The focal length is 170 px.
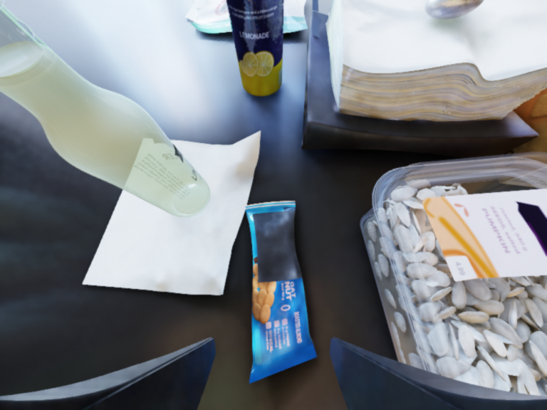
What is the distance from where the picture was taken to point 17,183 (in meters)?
0.194

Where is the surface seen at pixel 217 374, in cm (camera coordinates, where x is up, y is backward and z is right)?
(-13.3, -13.0, -4.4)

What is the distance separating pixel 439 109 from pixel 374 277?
0.575ft

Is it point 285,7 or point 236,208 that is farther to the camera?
point 285,7

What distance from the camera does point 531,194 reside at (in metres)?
0.106

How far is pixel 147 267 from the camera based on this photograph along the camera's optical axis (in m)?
0.156

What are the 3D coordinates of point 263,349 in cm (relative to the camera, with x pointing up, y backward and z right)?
(-10.8, -12.3, -0.8)

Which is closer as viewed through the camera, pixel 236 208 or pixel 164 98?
pixel 236 208

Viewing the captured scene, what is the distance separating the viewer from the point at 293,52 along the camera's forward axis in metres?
0.268

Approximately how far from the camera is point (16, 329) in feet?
0.471

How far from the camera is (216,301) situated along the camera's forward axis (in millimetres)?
148

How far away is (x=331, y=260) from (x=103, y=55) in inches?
18.45

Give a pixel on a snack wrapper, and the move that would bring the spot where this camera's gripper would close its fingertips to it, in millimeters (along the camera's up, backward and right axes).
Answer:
(273,258), offset (33, -52, 0)

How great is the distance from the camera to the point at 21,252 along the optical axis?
16.6 cm

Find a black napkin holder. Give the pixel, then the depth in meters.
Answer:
(456, 139), 0.163 meters

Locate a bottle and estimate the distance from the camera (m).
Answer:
(65, 101), 0.067 m

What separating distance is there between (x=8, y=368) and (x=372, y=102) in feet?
1.277

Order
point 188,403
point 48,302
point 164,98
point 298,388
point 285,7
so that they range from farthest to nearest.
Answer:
point 285,7 > point 164,98 > point 48,302 > point 298,388 > point 188,403

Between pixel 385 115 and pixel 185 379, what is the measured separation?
0.249 metres

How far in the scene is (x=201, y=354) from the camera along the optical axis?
0.256 ft
